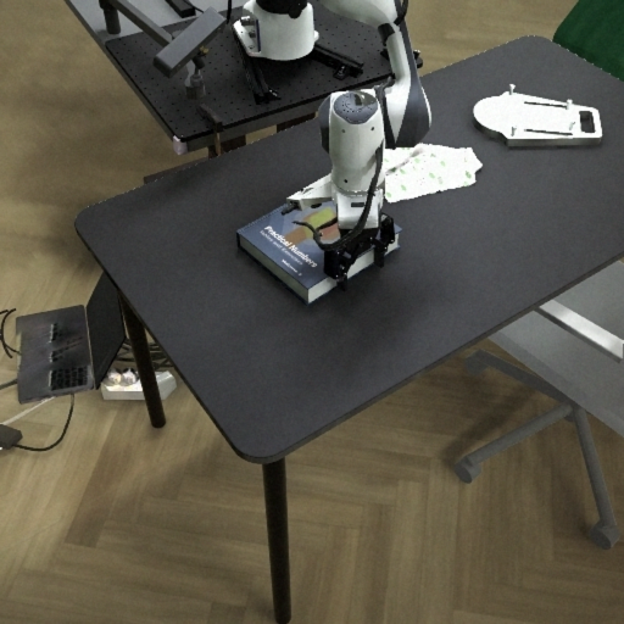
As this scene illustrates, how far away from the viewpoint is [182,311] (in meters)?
1.36

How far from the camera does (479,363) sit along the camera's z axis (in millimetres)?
2169

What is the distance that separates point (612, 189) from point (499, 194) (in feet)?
0.78

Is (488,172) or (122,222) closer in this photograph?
(122,222)

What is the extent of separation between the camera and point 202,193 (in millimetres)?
1576

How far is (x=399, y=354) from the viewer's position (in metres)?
1.30

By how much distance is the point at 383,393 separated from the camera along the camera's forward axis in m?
1.25

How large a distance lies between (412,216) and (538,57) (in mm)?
710

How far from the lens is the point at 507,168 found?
1.64 m

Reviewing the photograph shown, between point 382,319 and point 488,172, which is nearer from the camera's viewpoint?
point 382,319

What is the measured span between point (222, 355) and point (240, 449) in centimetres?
18.7

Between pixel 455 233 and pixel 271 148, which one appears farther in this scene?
pixel 271 148

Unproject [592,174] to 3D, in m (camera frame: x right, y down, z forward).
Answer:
(0.592, -0.289, 1.628)

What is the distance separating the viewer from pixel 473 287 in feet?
4.61

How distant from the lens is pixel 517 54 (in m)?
1.95

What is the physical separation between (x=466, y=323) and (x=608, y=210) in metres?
0.45

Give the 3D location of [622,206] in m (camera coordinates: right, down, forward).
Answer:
(0.626, -0.213, 1.561)
